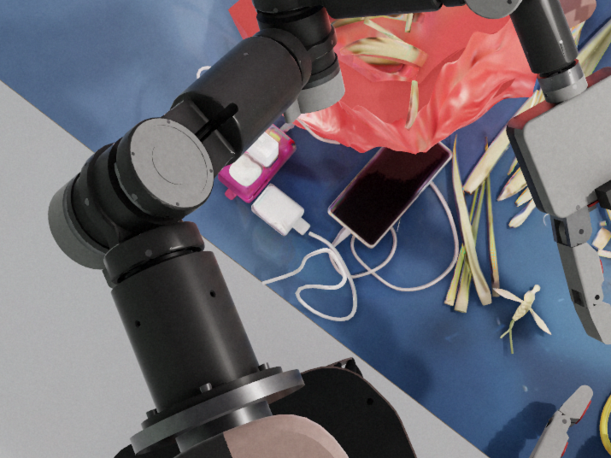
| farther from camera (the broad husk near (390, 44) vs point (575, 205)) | broad husk near (390, 44) |
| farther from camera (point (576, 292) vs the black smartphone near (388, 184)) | black smartphone near (388, 184) |
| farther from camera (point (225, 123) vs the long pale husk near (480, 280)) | long pale husk near (480, 280) |
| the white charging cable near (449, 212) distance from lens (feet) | 5.4 |
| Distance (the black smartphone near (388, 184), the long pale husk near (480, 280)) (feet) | 0.6 |
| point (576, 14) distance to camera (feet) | 5.5 |
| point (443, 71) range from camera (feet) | 5.3 |
